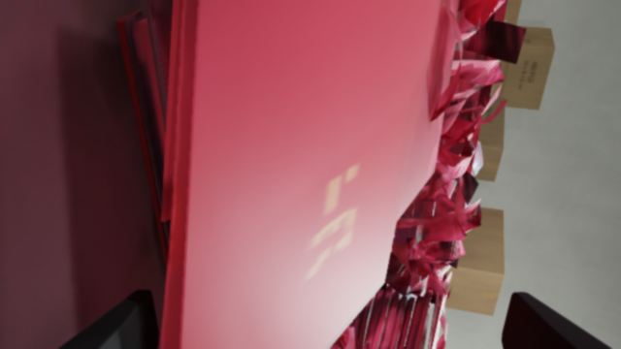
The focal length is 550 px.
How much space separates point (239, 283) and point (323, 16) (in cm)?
6.0

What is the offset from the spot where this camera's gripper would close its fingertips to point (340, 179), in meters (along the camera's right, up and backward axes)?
(0.004, 0.028, -0.036)

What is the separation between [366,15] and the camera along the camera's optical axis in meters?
0.140

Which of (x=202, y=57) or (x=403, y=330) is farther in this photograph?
(x=403, y=330)

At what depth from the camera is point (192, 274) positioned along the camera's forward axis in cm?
9.9

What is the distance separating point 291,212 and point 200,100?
0.162 feet

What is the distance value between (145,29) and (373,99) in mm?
68

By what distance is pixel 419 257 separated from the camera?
495 mm

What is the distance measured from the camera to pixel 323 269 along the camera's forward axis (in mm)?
161

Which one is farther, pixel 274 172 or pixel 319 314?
pixel 319 314

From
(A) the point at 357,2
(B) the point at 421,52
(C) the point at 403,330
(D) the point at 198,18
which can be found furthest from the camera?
(C) the point at 403,330

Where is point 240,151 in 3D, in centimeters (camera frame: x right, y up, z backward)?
(-1.3, 0.4, -10.3)

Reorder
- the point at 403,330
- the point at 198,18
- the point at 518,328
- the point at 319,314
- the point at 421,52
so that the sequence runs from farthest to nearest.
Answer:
the point at 403,330 → the point at 421,52 → the point at 319,314 → the point at 518,328 → the point at 198,18

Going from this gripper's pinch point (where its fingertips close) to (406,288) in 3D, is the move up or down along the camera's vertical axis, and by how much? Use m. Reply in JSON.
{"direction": "down", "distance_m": 0.077}

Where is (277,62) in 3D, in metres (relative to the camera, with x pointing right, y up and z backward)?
(-0.006, 0.022, -0.107)

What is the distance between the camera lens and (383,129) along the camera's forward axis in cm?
17.8

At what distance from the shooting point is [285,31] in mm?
106

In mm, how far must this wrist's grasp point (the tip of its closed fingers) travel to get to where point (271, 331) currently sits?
26

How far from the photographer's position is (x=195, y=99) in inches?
3.42

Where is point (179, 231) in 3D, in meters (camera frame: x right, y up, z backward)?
(-0.023, -0.010, -0.098)

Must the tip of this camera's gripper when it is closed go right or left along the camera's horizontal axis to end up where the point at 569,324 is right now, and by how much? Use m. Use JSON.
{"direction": "right", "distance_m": 0.041}

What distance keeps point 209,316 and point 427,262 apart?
1.266 feet

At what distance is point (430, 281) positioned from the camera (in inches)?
20.77

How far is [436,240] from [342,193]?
0.343 metres

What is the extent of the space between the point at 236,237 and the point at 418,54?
0.111 metres

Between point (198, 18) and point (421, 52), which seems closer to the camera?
point (198, 18)

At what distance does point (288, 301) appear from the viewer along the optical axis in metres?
0.144
